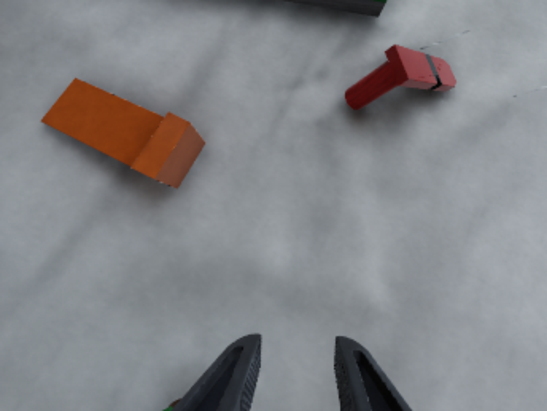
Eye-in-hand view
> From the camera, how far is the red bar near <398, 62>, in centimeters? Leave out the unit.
11.6
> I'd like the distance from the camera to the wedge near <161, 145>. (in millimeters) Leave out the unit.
120
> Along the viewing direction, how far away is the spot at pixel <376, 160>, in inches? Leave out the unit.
5.8
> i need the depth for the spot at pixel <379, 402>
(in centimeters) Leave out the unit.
7.0
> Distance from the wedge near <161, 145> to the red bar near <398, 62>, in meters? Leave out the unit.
0.106
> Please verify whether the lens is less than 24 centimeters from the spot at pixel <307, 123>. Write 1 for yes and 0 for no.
1
